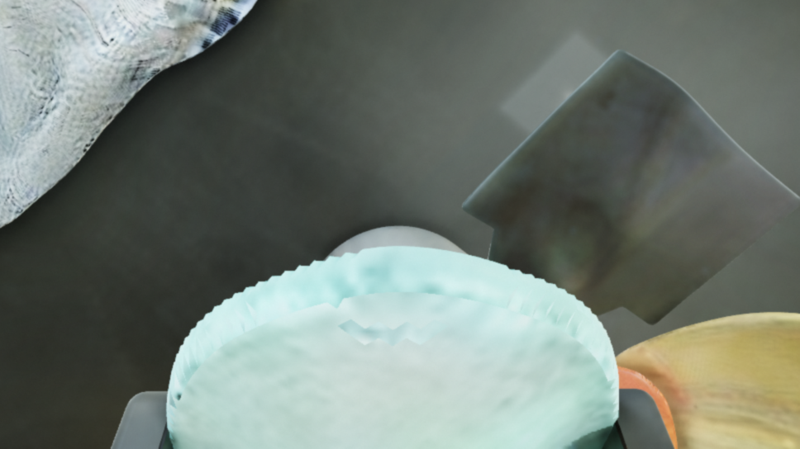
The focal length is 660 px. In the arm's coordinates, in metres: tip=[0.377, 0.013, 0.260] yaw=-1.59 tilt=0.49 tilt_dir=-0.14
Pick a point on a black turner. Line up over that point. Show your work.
Black turner: at (658, 180)
Where the gripper would land: (346, 190)
Error right in the picture: about 0.099 m
Error up in the picture: about 0.024 m
Picture right, in the arm's axes = (cos(yaw), sin(yaw)) = (cos(-1.59), sin(-1.59)) = (-0.019, -1.000)
Picture up, in the arm's axes = (-sin(yaw), cos(yaw)) = (1.000, -0.019)
Move = error right * picture right + error up * picture up = 0.099 * (-0.019, -1.000) + 0.024 * (1.000, -0.019) = (0.022, -0.099) m
New position = tip + move = (0.377, 0.013) + (0.022, -0.099) = (0.399, -0.086) m
Length of the move = sqrt(0.022^2 + (-0.099)^2) = 0.101 m
Lined up before moving (within 0.02 m)? 0.101 >= 0.02, so no
